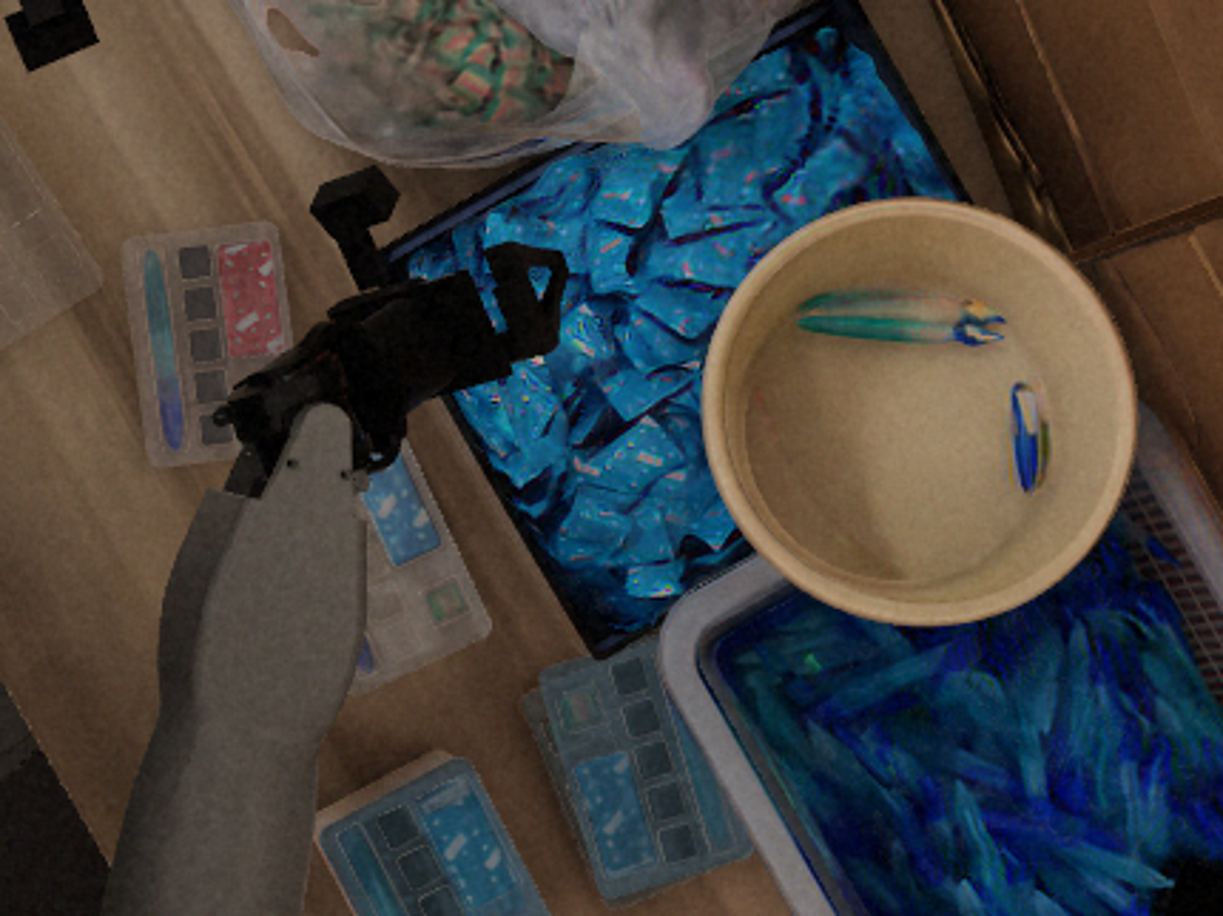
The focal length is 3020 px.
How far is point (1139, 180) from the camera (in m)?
1.805
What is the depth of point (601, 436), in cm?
191.0
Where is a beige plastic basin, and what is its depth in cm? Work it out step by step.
Position in the image: (874, 476)
Edge pixels: (700, 411), (1137, 411)
Size in the image = 1137 - 700 = 437 px
Actual size ≈ 26.0 cm
Distance = focal length * actual size / size in the image = 3020 * 26.0 / 437 = 179.7 cm
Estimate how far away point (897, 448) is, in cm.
188.4
